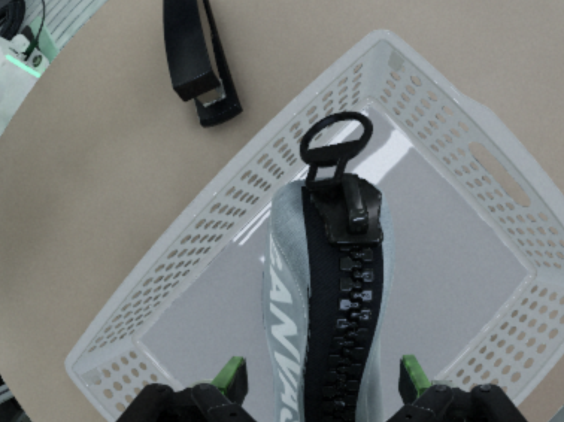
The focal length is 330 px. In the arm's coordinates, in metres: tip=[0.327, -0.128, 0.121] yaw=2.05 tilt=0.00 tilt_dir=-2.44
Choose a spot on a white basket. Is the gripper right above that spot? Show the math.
White basket: at (452, 236)
Going straight down, the gripper lands at: (324, 338)
Offset right in the image ≈ 0.091 m
Offset up in the image ≈ 0.071 m
Image right, in the arm's axes = (cos(yaw), sin(yaw)) = (cos(2.05), sin(2.05)) = (-0.461, 0.887)
Image up, in the arm's axes = (-sin(yaw), cos(yaw)) = (-0.887, -0.461)
Move = offset right × image right + offset up × image up = 0.091 × (-0.461, 0.887) + 0.071 × (-0.887, -0.461) = (-0.105, 0.048) m
New position = tip + move = (0.327, -0.128) + (-0.105, 0.048) = (0.222, -0.080) m
Distance to move = √((-0.105)² + 0.048²) = 0.115 m
Lined up (within 0.02 m)? 0.115 ≥ 0.02, so no
